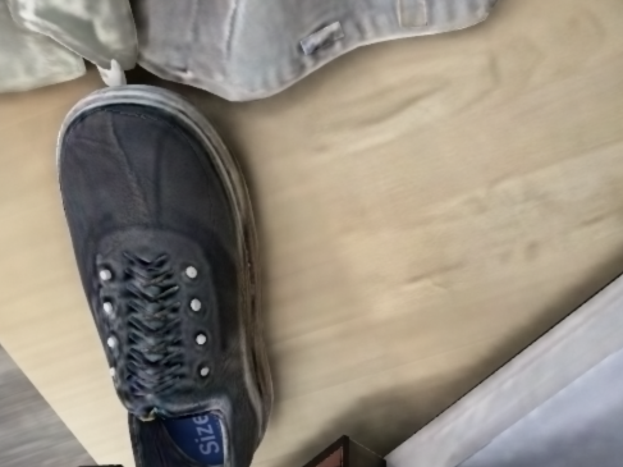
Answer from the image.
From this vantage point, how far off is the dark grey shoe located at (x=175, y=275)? approx. 278 mm
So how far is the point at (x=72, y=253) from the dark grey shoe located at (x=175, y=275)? approx. 95 mm
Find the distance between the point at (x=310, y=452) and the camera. approx. 406 mm
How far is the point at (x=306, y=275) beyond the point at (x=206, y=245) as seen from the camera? approx. 57 mm
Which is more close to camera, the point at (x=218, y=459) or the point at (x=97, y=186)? the point at (x=97, y=186)
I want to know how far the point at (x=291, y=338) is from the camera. approx. 362 mm
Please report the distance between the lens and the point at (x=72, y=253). approx. 344 mm
